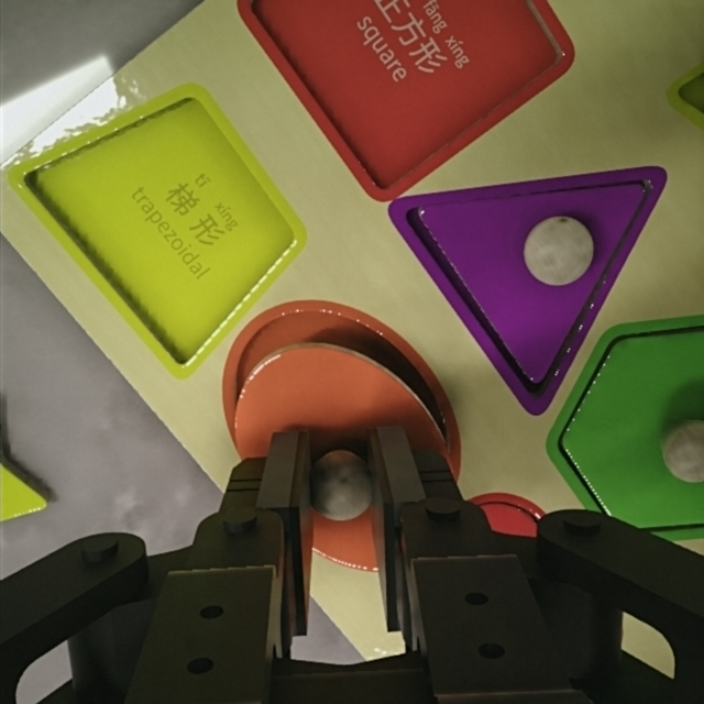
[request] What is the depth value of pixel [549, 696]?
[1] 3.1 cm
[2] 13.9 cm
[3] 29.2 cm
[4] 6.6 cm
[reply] [4] 6.6 cm
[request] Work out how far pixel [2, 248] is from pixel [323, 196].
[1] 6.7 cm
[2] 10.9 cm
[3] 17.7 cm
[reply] [1] 6.7 cm
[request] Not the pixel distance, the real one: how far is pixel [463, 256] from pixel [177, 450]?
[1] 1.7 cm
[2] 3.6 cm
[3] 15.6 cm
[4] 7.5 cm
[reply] [4] 7.5 cm
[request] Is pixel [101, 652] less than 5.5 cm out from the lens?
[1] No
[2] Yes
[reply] [1] No
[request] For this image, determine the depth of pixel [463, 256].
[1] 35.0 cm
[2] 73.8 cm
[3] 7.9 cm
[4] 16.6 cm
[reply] [4] 16.6 cm
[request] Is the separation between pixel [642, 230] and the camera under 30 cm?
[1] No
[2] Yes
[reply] [2] Yes
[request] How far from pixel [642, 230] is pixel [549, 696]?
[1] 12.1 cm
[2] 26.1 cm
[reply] [1] 12.1 cm
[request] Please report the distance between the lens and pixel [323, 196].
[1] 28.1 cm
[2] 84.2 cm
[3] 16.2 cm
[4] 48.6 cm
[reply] [3] 16.2 cm
